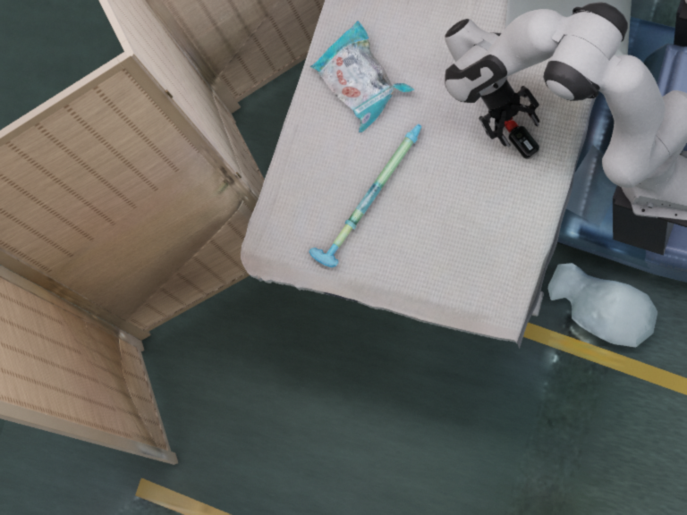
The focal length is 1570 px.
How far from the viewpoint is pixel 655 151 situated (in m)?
3.422

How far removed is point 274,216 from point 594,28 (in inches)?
41.94

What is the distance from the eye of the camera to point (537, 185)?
385.0 cm

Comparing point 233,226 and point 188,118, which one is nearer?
point 188,118

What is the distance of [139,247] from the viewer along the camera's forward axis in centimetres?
395.2

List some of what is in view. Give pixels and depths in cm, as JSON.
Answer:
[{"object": "black bottle", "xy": [521, 146], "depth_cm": 385.0}]

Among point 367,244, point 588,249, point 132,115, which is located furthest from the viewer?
point 588,249

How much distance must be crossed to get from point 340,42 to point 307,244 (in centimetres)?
52.0

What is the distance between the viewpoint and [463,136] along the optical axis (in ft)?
12.831

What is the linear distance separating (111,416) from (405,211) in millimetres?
932

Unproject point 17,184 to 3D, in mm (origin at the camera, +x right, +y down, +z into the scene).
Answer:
(-681, -152, 3280)

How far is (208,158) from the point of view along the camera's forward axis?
12.074ft

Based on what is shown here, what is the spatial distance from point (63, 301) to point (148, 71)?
1045 millimetres

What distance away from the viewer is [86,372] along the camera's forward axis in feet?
13.051

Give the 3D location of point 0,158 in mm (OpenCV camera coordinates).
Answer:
(-683, -197, 3130)

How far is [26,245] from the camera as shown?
3599 millimetres

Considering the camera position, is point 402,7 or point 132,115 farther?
point 402,7

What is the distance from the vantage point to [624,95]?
10.634 ft
